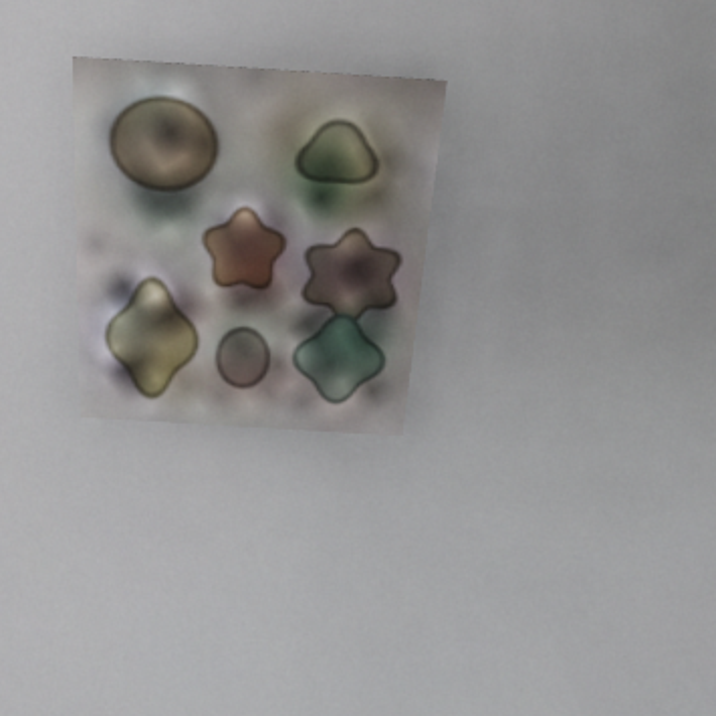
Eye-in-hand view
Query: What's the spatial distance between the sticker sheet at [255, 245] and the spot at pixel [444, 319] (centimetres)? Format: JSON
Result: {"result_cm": 4.4}
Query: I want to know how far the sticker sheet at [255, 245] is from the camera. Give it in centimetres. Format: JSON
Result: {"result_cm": 20.7}
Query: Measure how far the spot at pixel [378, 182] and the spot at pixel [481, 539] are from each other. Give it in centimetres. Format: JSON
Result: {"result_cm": 8.9}
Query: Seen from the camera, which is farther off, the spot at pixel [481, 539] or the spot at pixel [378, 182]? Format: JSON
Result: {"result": "spot at pixel [481, 539]"}
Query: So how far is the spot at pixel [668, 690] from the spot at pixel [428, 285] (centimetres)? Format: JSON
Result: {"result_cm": 12.7}
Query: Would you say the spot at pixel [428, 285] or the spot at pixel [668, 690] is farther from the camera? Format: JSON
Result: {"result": "spot at pixel [668, 690]"}
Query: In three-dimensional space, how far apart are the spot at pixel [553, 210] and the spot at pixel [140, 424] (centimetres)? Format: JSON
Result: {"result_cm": 10.0}
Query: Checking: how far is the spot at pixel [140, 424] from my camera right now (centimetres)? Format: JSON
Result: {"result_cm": 22.3}
